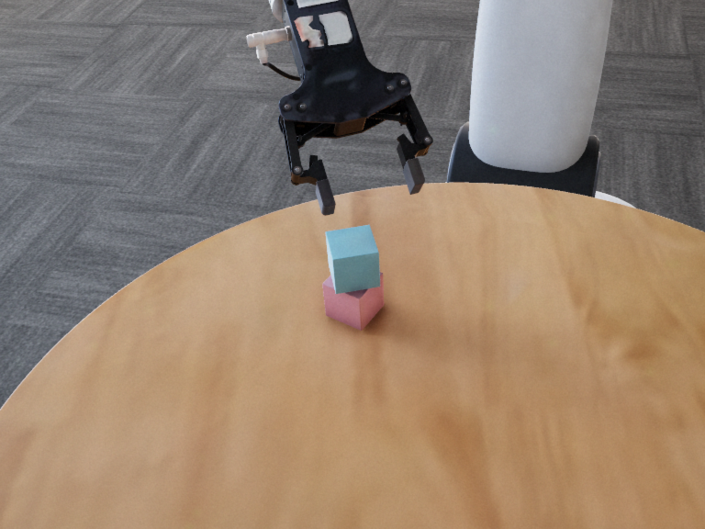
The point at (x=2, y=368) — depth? about 155.9 centimeters
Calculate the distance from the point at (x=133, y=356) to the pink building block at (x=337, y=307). about 14.1 centimeters
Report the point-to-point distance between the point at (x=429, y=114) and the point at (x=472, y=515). about 191.5 centimeters
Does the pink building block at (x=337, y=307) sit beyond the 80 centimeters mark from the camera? nope
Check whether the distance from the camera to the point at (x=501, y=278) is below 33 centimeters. nope
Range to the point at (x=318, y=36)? about 51.0 centimeters
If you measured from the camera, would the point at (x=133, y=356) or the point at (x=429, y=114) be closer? the point at (x=133, y=356)
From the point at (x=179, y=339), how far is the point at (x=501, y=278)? about 23.1 centimeters
